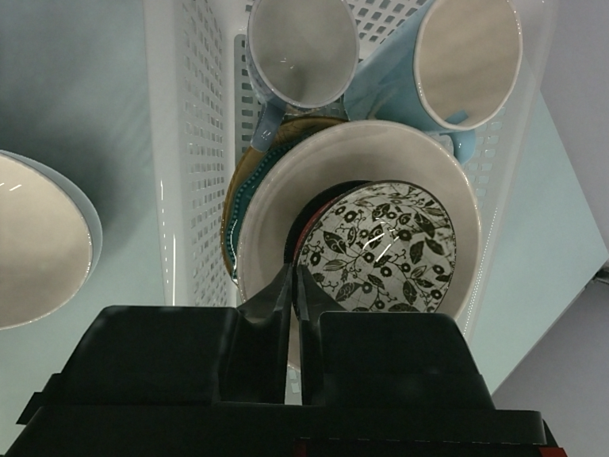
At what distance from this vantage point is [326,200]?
212mm

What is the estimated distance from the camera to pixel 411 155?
19.4 centimetres

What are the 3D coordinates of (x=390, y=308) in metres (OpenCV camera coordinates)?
(0.067, 0.062, 0.193)

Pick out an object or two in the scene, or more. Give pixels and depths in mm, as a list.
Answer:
- grey mug (292, 66): 222 mm
- white plastic basket (164, 117): 125 mm

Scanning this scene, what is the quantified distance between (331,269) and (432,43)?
200mm

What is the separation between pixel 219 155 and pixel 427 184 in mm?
176

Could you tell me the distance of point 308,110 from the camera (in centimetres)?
16.4

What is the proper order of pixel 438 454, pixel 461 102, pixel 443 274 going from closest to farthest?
pixel 438 454 → pixel 443 274 → pixel 461 102

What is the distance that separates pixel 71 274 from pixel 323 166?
0.222 metres

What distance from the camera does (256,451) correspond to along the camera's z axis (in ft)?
0.083

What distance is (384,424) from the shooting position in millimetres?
27

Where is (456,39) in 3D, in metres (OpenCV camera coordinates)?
(0.115, -0.143, 0.188)

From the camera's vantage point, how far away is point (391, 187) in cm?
15.1

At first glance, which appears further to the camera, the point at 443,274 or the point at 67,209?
the point at 67,209

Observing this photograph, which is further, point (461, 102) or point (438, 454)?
point (461, 102)

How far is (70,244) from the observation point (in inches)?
8.17

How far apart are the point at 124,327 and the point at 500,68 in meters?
0.248

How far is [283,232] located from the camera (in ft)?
0.742
